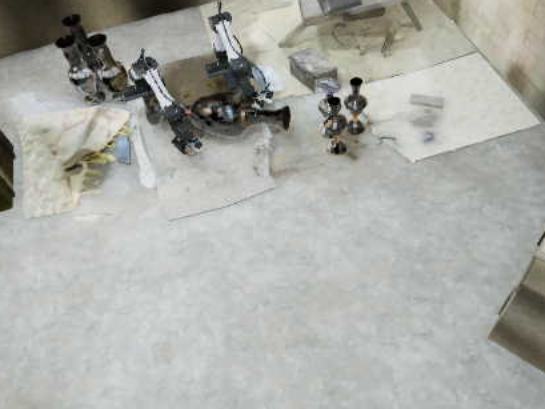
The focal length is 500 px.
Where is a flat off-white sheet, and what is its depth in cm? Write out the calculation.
Location: (479, 111)
Opposite edges: (370, 128), (510, 89)
Size in pixels = √((510 - 370)² + (128 - 89)²) = 145 px
Actual size ≈ 76.9 cm
Distance = focal length · actual size / size in pixels = 500 · 76.9 / 145 = 265.2 cm
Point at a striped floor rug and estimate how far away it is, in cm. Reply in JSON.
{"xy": [44, 155], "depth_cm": 262.1}
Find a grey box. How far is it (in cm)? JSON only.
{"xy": [317, 67], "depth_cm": 266.9}
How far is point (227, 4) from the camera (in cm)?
329.0
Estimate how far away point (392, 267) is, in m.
2.059
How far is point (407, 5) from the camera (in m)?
2.779
